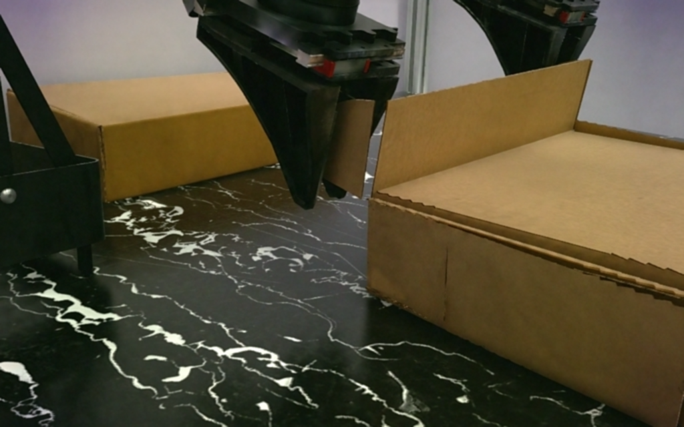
What's the distance from my viewpoint to the surface at (447, 63)? Somewhere near 113.7 cm.
quick q: the surface at (351, 414) farther from cam than the open brown cardboard box at pixel (512, 191)? No.
So how far away from us is the surface at (459, 72) in this picture? Roughly 112.6 cm from the viewpoint.
In this picture, how far from the camera is the surface at (298, 275)? Around 44.0 cm.
Depth estimate for the surface at (448, 373), please. Close to 34.0 cm.
